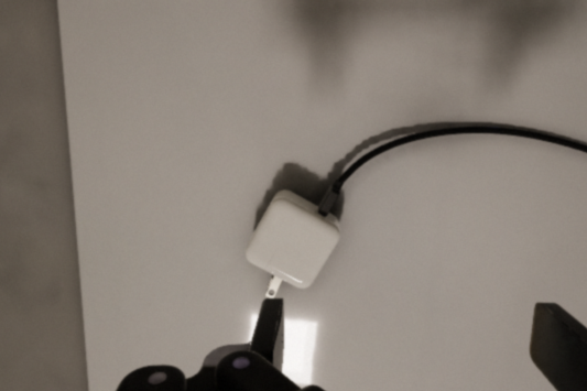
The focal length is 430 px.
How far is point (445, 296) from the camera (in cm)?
28.2
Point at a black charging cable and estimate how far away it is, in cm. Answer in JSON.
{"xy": [388, 147], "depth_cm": 24.9}
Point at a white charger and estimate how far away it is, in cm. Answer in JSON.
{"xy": [304, 242], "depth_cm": 24.5}
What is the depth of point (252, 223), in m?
0.272
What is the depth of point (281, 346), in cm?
13.0
